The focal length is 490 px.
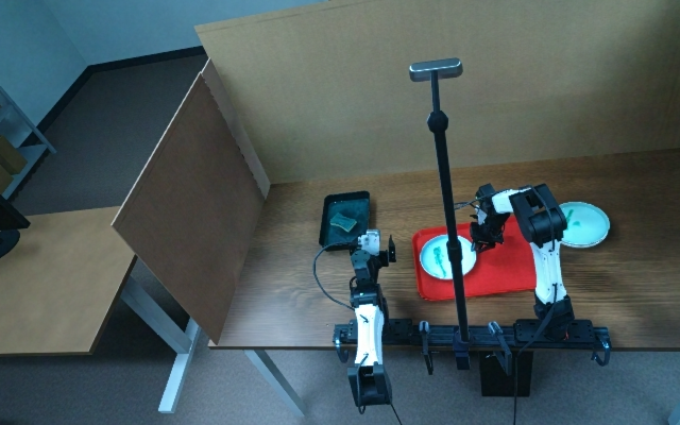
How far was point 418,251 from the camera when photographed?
170.9 cm

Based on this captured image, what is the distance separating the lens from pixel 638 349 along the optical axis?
1.33 metres

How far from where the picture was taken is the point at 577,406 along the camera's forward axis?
1.94 m

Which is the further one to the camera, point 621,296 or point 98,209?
point 98,209

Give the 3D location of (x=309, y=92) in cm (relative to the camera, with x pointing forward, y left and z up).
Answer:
(176.9, 11.0, 43.5)

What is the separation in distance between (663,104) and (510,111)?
489 mm

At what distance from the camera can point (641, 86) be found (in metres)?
1.59

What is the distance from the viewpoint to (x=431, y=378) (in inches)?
84.73

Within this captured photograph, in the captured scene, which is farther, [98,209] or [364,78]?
[98,209]

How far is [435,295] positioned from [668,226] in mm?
771

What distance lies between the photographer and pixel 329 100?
178.2cm

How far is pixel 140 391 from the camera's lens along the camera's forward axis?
97.00 inches

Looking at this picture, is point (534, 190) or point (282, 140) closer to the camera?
point (534, 190)

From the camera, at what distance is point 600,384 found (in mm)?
1972

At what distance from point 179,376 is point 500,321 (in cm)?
168.3

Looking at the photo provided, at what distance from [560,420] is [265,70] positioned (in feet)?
5.76

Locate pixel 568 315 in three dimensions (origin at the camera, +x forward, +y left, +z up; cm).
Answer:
(130.7, -61.6, -27.6)

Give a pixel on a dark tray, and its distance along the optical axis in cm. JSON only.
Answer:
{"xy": [345, 204], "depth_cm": 194.5}
